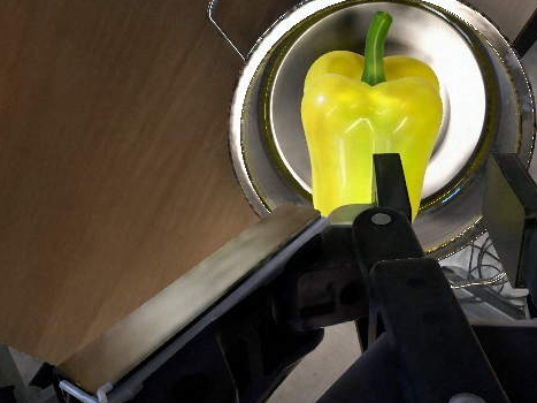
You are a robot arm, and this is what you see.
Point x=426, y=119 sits 2 cm from the gripper's fingertips.
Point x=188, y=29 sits 11 cm from the gripper's fingertips.
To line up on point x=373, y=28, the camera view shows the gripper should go up.
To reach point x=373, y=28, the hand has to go left.
